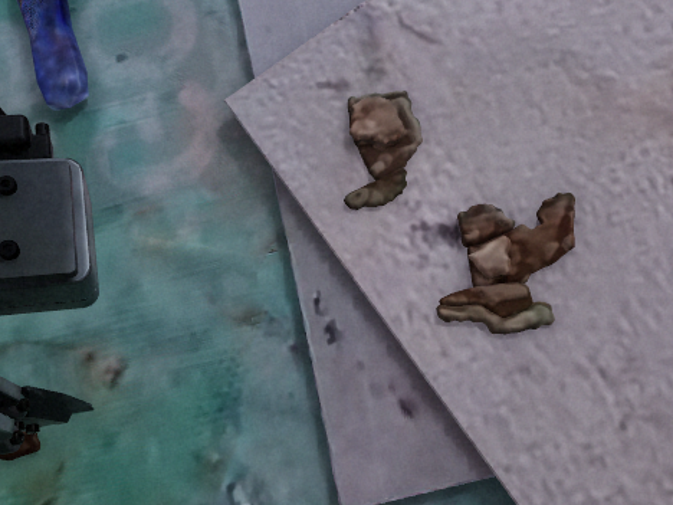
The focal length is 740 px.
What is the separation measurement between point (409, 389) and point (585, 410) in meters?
0.081

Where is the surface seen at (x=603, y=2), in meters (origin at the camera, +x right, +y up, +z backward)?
(0.138, 0.129, -0.384)

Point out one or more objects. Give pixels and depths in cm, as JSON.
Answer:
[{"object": "white textured tile", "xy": [650, 154], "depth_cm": 35.3}, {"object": "lumpy brown fragment", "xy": [373, 115], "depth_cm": 38.3}, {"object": "blue handled putty knife", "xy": [52, 17], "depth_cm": 46.0}]

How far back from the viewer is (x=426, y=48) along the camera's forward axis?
0.398 m

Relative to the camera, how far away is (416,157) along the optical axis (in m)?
0.380

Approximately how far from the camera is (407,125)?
0.383m

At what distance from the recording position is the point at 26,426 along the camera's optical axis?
306 millimetres

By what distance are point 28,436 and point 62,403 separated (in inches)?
3.79

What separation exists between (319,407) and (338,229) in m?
0.089

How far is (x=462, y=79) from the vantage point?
38.8cm

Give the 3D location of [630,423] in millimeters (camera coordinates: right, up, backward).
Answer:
(129, -75, -318)

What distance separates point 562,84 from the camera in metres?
0.375

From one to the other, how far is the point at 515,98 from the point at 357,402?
172 mm

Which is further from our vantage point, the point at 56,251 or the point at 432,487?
the point at 432,487

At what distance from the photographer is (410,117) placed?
38.2 centimetres

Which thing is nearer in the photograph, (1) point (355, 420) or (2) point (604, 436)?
(2) point (604, 436)

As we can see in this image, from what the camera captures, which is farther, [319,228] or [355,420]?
[319,228]

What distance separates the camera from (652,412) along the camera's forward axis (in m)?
0.318
